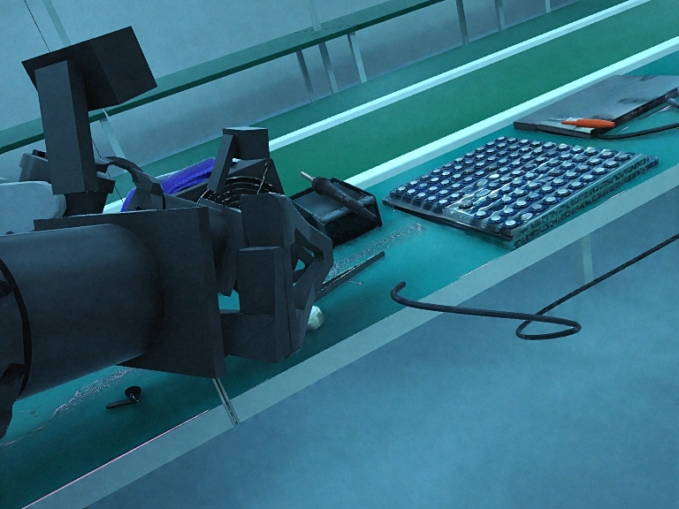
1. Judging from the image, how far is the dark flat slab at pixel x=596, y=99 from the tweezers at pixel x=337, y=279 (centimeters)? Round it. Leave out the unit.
52
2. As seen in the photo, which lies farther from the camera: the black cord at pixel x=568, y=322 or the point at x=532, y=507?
point at x=532, y=507
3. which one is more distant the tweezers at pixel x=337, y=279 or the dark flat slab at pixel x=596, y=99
dark flat slab
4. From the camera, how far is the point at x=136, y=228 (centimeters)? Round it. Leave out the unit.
22
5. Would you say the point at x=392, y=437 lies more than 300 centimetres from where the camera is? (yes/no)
no
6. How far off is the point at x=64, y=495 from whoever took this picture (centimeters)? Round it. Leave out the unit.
40
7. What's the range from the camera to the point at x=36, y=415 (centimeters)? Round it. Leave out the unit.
49
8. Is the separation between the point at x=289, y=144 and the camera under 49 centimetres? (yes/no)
no
